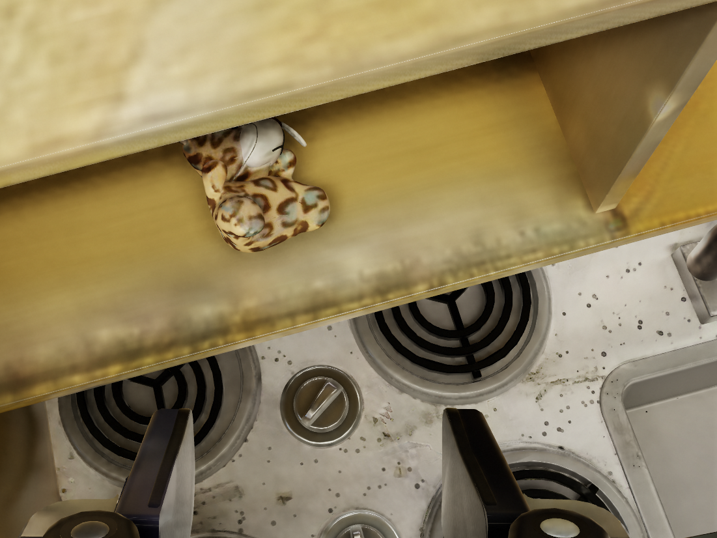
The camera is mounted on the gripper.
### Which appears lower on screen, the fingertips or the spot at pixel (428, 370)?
The fingertips

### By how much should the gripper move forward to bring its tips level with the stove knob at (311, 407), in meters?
0.387

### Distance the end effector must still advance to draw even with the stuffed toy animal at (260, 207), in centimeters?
19.2

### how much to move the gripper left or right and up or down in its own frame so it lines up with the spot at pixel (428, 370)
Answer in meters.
right 0.080, down 0.136

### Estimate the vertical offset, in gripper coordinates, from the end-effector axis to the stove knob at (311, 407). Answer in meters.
down 0.154

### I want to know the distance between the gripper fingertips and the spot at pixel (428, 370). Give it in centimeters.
43.3

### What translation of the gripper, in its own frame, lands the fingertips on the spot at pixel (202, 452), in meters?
left 0.066, down 0.187, forward 0.390

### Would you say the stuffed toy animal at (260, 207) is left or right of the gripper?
left

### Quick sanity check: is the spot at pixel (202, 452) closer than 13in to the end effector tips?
No

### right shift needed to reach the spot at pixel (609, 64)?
Yes

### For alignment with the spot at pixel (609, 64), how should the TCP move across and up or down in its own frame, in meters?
right 0.104, up 0.063

